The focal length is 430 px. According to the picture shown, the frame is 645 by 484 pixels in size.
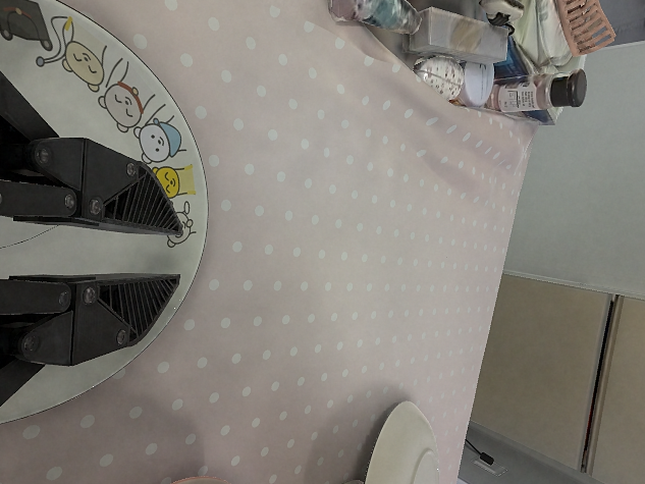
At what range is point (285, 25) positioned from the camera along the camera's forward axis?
336 millimetres

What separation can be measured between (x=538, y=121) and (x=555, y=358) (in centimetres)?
95.6

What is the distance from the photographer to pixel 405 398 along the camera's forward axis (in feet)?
1.760

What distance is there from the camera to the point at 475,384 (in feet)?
2.194

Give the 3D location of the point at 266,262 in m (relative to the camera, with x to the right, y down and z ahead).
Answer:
(-0.047, 0.017, 0.359)

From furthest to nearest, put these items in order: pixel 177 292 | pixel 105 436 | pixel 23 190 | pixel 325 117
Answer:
1. pixel 325 117
2. pixel 105 436
3. pixel 177 292
4. pixel 23 190

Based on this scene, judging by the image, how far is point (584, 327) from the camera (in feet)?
4.153

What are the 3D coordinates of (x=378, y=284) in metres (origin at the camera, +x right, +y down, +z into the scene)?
(0.061, 0.047, 0.466)

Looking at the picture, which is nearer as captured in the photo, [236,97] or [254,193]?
[236,97]

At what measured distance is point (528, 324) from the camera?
138.1cm

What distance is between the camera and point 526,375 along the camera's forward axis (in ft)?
4.492

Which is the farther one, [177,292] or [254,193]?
[254,193]

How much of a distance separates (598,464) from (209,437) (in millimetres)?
1322

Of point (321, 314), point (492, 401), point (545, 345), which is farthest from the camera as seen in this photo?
point (492, 401)

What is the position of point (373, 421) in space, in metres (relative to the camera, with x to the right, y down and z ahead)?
(0.060, 0.210, 0.498)

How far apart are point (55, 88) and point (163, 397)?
0.217 metres

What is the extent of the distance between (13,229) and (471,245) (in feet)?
1.715

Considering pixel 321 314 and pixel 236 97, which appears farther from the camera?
pixel 321 314

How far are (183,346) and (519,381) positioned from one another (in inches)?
53.23

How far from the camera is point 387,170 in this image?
44.6 centimetres

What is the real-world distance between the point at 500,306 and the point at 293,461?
47.91 inches

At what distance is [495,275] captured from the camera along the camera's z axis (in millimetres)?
660

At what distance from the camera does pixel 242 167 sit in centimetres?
33.0
